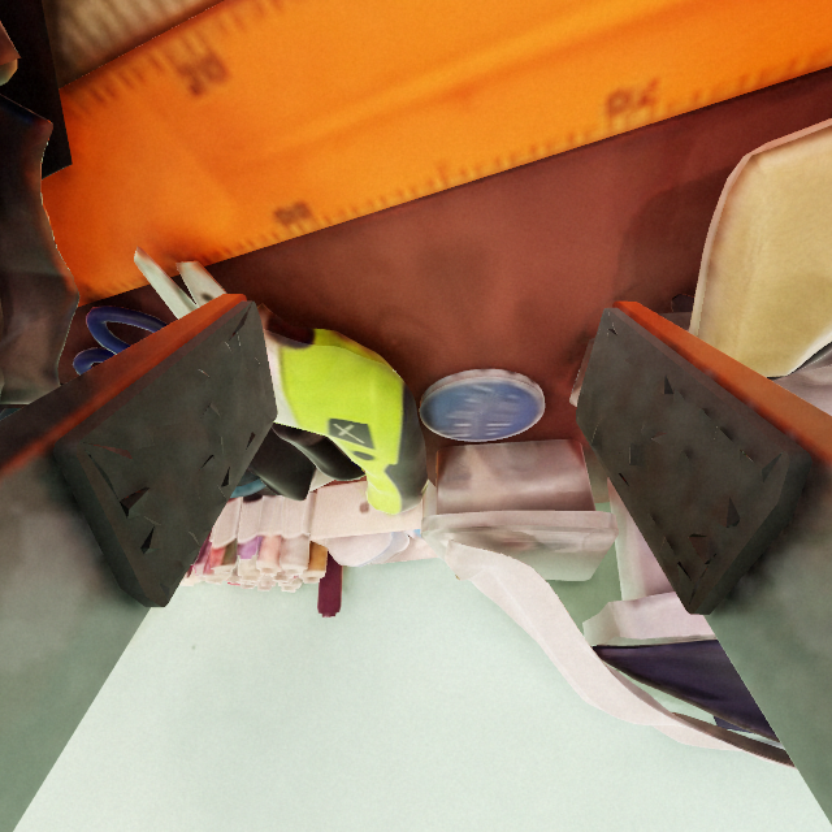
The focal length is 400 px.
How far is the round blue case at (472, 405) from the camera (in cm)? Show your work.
Physical span ≈ 7.0 cm
Opposite edges: (419, 405), (544, 405)
Span in the image = 544 − 419 = 125 px
Depth = focal length × physical span / span in the image = 400 × 7.0 / 125 = 22.4 cm
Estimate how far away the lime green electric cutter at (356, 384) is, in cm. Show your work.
Physical span ≈ 4.8 cm
Opposite edges: (315, 432), (381, 356)
Span in the image = √((381 − 315)² + (432 − 356)²) = 101 px
Depth = focal length × physical span / span in the image = 400 × 4.8 / 101 = 19.0 cm
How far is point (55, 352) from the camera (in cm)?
14.4
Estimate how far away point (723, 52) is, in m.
0.09
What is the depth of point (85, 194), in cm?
12.5
